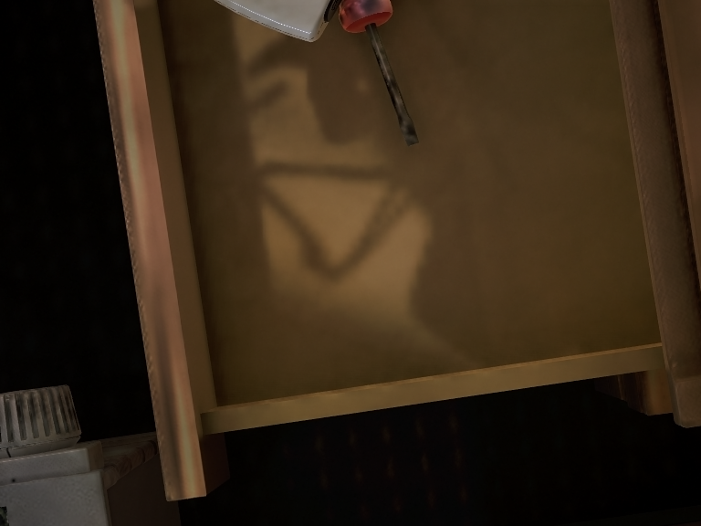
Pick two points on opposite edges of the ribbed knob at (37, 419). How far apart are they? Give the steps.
Actual span: about 2.8 cm
Opposite edges: (32, 389), (41, 442)
Span in pixels = sqrt((41 - 32)^2 + (442 - 389)^2) = 54 px
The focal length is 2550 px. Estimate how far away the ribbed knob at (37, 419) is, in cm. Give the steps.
Depth = focal length * actual span / span in pixels = 2550 * 2.8 / 54 = 132.2 cm
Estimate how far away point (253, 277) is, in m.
1.37
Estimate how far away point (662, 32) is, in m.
1.23
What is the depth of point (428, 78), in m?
1.38
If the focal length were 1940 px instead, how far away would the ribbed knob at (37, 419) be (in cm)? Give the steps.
Depth = focal length * actual span / span in pixels = 1940 * 2.8 / 54 = 100.6 cm
